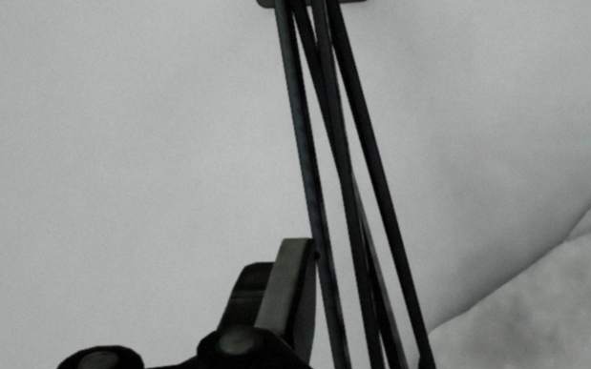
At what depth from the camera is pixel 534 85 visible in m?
0.498

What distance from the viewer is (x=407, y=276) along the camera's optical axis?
0.983 ft

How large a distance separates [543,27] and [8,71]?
1.177 feet

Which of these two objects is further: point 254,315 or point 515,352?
point 515,352

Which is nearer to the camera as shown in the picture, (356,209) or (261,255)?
(356,209)

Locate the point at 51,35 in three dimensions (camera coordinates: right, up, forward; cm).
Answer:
(-16.4, 10.0, 53.5)

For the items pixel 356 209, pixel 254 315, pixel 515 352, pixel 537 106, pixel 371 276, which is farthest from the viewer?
pixel 537 106

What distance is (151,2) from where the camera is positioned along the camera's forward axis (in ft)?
1.721

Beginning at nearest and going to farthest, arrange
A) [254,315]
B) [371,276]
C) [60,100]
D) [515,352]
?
[254,315] < [371,276] < [515,352] < [60,100]

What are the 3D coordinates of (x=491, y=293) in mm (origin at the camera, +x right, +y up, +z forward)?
(131, -73, 512)

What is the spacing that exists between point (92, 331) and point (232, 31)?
0.744ft

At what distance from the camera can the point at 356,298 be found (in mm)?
524

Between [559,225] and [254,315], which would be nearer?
[254,315]

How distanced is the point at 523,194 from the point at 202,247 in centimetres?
21.8

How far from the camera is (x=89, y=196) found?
54.1 cm

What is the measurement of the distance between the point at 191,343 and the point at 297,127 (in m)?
0.305

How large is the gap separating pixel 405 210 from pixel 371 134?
22.5 centimetres

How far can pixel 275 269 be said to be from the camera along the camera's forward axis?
13.8 cm

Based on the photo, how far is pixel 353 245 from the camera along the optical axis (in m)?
0.275

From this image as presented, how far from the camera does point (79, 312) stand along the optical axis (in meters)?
0.548

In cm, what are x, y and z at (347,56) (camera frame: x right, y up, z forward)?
(2.0, 4.9, 29.6)

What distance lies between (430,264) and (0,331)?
301 mm

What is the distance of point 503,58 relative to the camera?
1.636ft
